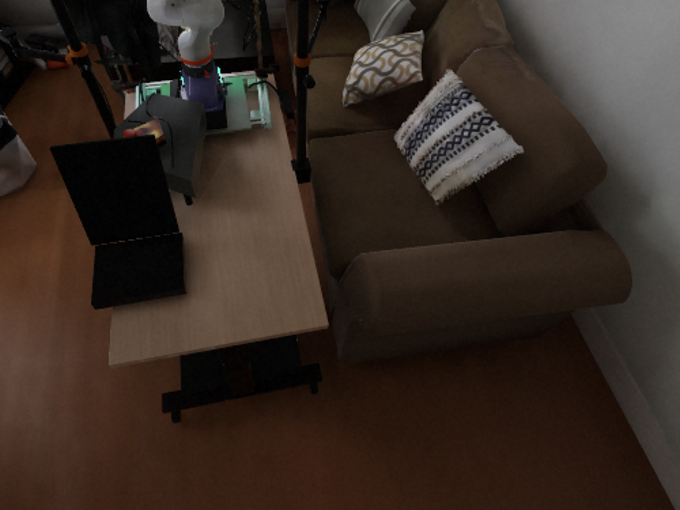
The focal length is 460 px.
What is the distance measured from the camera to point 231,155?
5.492ft

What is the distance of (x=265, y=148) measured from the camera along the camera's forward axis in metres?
1.704

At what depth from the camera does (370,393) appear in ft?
6.636

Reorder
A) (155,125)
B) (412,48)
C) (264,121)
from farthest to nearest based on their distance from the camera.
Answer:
(412,48) > (264,121) > (155,125)

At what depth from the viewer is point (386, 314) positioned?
4.826 ft

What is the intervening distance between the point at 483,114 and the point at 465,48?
437 mm

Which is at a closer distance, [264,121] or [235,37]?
[264,121]

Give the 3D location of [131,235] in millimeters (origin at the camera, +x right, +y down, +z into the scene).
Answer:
(-651, -63, 1413)

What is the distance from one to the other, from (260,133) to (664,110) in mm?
1444

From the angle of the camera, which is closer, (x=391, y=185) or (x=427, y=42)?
(x=391, y=185)

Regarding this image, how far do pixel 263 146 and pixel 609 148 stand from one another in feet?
4.576

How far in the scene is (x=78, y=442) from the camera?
183.3cm

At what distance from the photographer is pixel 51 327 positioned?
6.713ft

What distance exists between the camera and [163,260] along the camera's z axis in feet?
4.573

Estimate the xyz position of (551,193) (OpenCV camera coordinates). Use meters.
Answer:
(0.759, -0.225, 1.668)

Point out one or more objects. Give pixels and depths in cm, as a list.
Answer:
- fringed pillow (452, 116): 182.3 cm
- gray striped pillow (380, 11): 242.1 cm
- laptop (125, 192): 130.5 cm
- wavy patterned pillow (392, 57): 209.1 cm

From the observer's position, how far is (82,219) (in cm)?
133.2

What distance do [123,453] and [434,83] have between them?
6.857ft
